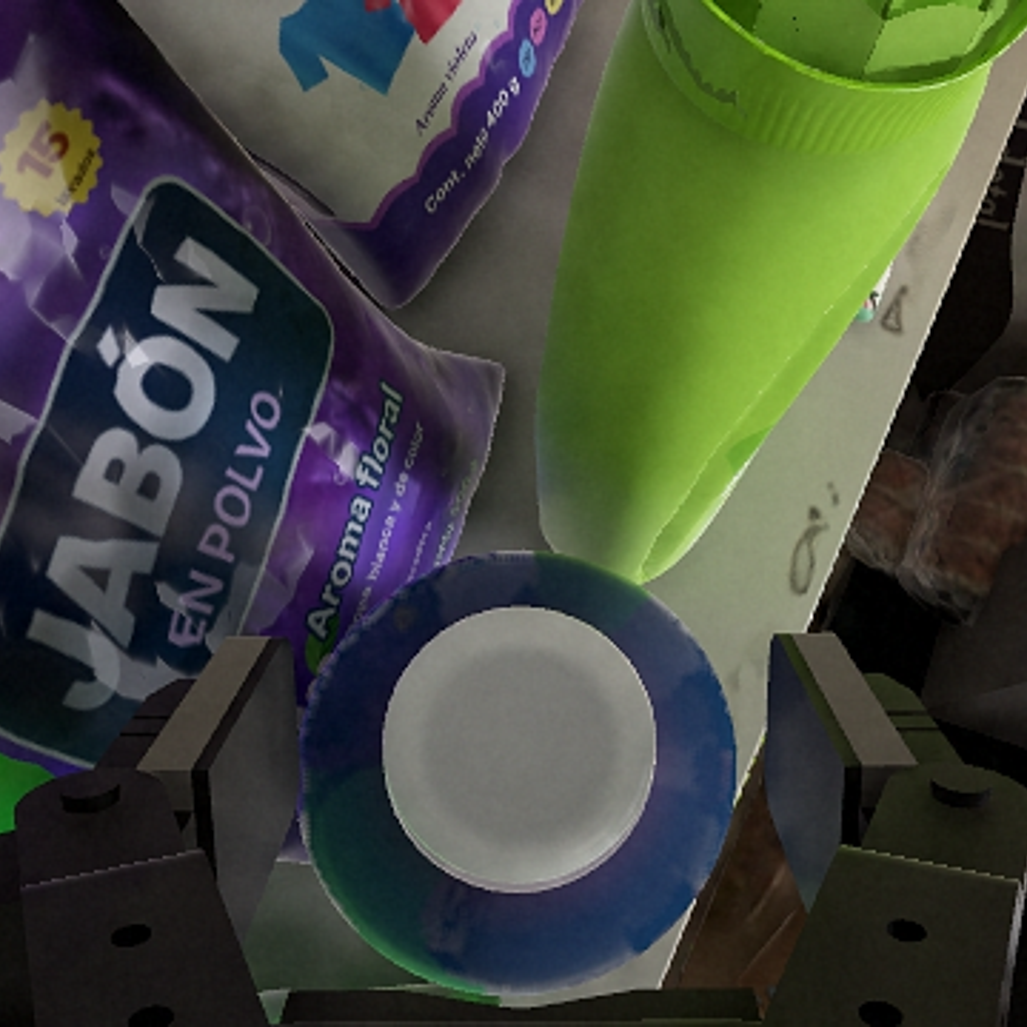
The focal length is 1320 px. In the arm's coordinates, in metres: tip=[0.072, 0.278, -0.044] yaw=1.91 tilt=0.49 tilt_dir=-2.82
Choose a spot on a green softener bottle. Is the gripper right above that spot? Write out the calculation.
Green softener bottle: pixel (688, 226)
Spot straight below the gripper: (531, 729)
Error right in the picture ≈ 0.026 m
Error up in the picture ≈ 0.079 m
Picture right, in the arm's axes = (cos(yaw), sin(yaw)) = (cos(1.91), sin(1.91)) = (-0.333, 0.943)
Picture up, in the arm's axes = (-sin(yaw), cos(yaw)) = (-0.943, -0.333)
Move = error right × picture right + error up × picture up = 0.026 × (-0.333, 0.943) + 0.079 × (-0.943, -0.333) = (-0.083, -0.002) m
New position = tip + move = (0.072, 0.278) + (-0.083, -0.002) = (-0.011, 0.276) m
Length of the move = √((-0.083)² + (-0.002)²) = 0.083 m
Lined up (within 0.02 m)? 0.083 ≥ 0.02, so no
